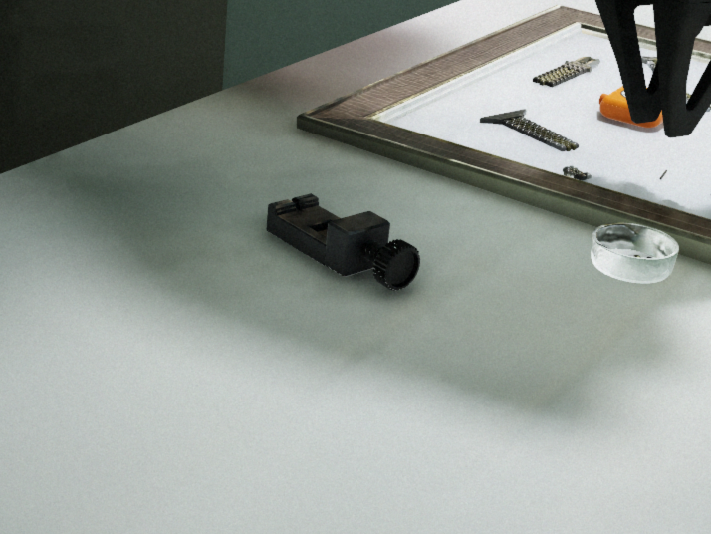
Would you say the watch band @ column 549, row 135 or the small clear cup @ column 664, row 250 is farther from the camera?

The watch band

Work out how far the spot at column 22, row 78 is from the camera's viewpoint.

168.7 cm

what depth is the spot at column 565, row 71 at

87.0 cm

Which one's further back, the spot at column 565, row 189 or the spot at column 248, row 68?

The spot at column 248, row 68

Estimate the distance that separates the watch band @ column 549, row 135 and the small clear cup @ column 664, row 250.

14.0 cm

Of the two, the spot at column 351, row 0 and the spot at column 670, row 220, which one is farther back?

The spot at column 351, row 0

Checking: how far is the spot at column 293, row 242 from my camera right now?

62.9 cm

